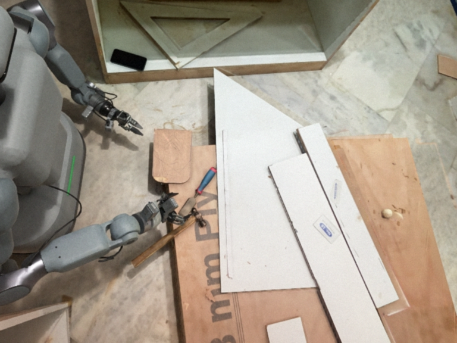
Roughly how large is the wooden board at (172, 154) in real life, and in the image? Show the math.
Physical size ≈ 25.7 cm
Endpoints: (171, 184), (173, 129)
Size in the image = √((173 − 171)² + (184 − 129)²) = 55 px
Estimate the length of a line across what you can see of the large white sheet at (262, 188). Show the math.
Physical size ≈ 90.9 cm
Endpoints: (257, 96), (268, 289)
Size in the image = √((268 − 257)² + (289 − 96)²) = 193 px
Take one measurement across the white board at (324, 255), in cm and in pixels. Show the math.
Physical size ≈ 19.8 cm
Endpoints: (308, 263), (347, 246)
Size in the image = √((347 − 308)² + (263 − 246)²) = 43 px
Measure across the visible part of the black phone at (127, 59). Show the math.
Physical size ≈ 16.4 cm
Endpoints: (111, 55), (145, 65)
Size in the image = √((145 − 111)² + (65 − 55)²) = 35 px
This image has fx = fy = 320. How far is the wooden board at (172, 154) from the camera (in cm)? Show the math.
Depth = focal length × physical size ÷ size in the image = 320 × 25.7 ÷ 55 = 149.5 cm
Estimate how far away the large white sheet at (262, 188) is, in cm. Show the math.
Depth = focal length × physical size ÷ size in the image = 320 × 90.9 ÷ 193 = 150.7 cm
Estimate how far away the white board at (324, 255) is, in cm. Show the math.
Depth = focal length × physical size ÷ size in the image = 320 × 19.8 ÷ 43 = 147.3 cm
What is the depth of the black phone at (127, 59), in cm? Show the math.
Depth = focal length × physical size ÷ size in the image = 320 × 16.4 ÷ 35 = 149.9 cm
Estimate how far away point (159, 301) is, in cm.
139.0
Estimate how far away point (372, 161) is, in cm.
166.2
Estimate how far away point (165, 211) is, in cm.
117.5
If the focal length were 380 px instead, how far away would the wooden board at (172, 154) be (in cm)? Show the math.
Depth = focal length × physical size ÷ size in the image = 380 × 25.7 ÷ 55 = 177.6 cm
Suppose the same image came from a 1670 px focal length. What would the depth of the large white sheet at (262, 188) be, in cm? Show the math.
Depth = focal length × physical size ÷ size in the image = 1670 × 90.9 ÷ 193 = 786.5 cm
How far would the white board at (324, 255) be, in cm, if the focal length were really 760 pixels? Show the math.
Depth = focal length × physical size ÷ size in the image = 760 × 19.8 ÷ 43 = 350.0 cm
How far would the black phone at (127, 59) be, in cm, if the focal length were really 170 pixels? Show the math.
Depth = focal length × physical size ÷ size in the image = 170 × 16.4 ÷ 35 = 79.7 cm
